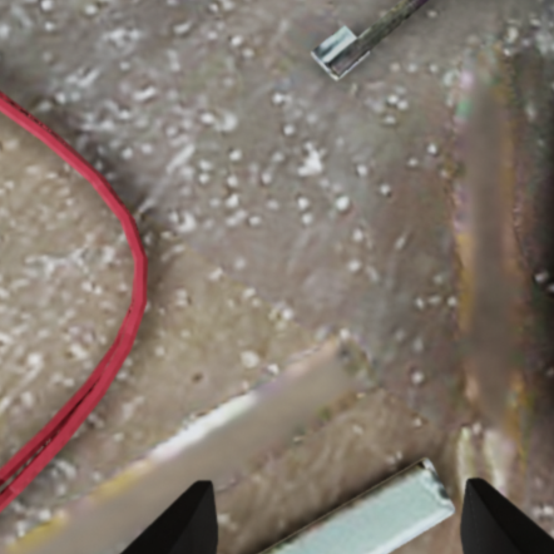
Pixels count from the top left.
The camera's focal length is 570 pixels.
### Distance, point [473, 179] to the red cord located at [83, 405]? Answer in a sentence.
distance from point [473, 179] to the red cord located at [83, 405] is roughly 0.131 meters

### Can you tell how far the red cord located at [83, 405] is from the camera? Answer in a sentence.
The camera's distance to the red cord located at [83, 405] comes out to 0.149 meters.

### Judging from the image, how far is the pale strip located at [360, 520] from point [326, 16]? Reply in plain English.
Straight-line distance, the pale strip located at [360, 520] to point [326, 16]: 0.155 meters.

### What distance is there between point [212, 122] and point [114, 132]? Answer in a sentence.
The actual distance between point [212, 122] and point [114, 132] is close to 0.029 meters.

